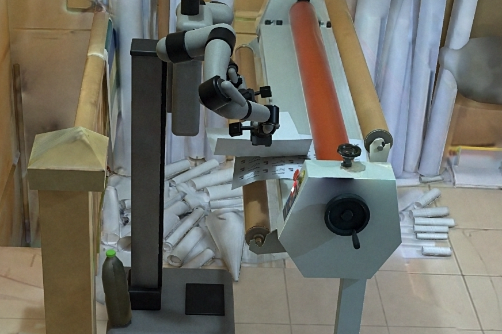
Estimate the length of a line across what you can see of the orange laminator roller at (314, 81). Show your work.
True size ≈ 12.3 cm
Edges: (301, 84), (332, 78)
Size in the image = √((332 − 301)² + (84 − 78)²) = 32 px
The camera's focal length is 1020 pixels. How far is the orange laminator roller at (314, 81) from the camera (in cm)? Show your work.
Distance = focal length × true size / size in the image = 1020 × 12.3 / 32 = 392.1 cm
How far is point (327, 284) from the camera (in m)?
4.44
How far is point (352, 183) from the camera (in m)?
3.14
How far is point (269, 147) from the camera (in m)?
3.52
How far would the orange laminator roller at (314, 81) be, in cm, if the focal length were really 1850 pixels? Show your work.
Distance = focal length × true size / size in the image = 1850 × 12.3 / 32 = 711.1 cm
